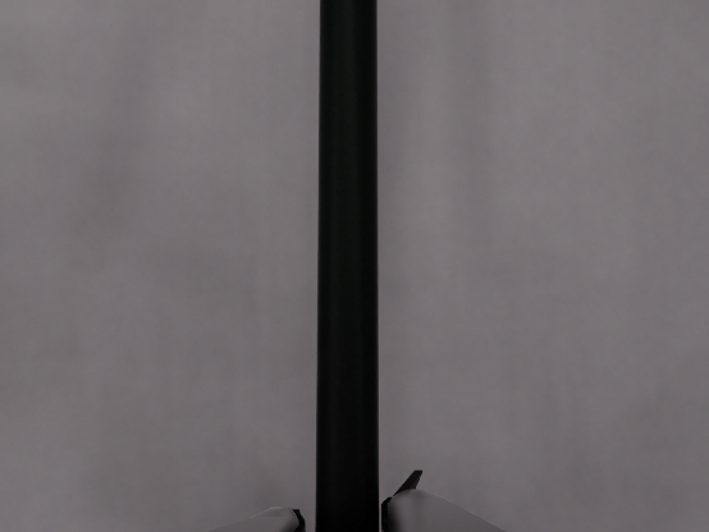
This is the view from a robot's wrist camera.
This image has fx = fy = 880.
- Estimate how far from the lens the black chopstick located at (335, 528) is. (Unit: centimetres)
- 7.6 cm from the camera.
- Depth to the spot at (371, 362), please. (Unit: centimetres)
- About 7.8 cm from the camera.
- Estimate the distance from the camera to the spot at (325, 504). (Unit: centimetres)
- Looks like 7.6 cm.
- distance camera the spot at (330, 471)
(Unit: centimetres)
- Roughly 7.6 cm.
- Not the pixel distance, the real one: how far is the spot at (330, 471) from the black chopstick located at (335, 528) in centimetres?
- Close to 0.5 cm.
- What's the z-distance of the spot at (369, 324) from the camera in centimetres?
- About 7.8 cm from the camera.
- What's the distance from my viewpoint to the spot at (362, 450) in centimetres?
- The spot at (362, 450) sits about 7.6 cm away.
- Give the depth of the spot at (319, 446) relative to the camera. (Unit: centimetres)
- Maybe 7.7 cm.
